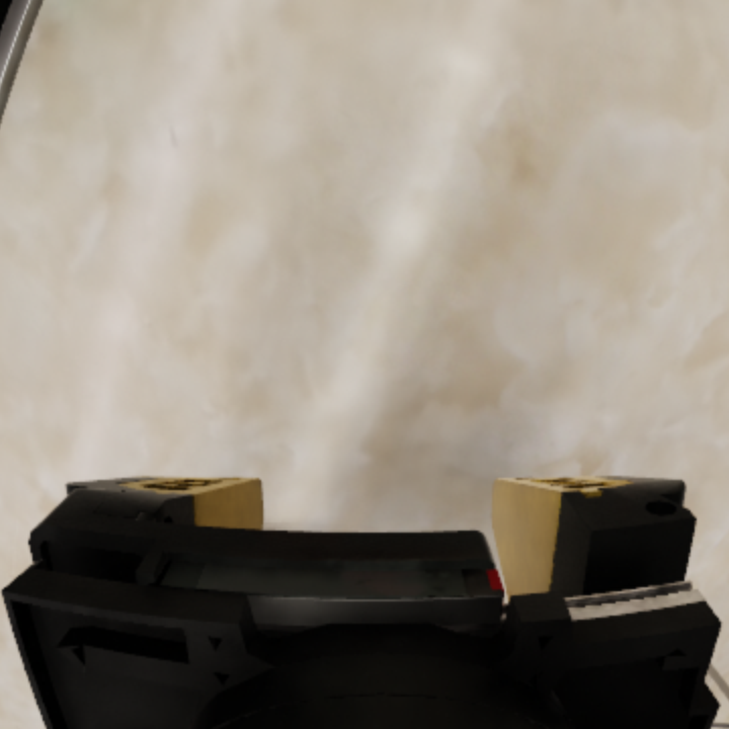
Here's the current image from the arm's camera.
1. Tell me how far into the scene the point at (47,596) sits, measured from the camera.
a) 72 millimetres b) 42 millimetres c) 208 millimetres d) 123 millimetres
a)
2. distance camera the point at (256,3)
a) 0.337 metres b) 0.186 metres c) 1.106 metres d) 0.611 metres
b)
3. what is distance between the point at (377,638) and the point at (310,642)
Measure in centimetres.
0.8 centimetres
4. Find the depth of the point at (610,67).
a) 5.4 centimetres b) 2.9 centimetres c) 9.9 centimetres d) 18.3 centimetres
d)
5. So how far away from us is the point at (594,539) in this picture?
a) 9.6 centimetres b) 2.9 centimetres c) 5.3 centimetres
a)
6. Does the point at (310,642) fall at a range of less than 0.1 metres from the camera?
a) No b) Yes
b)
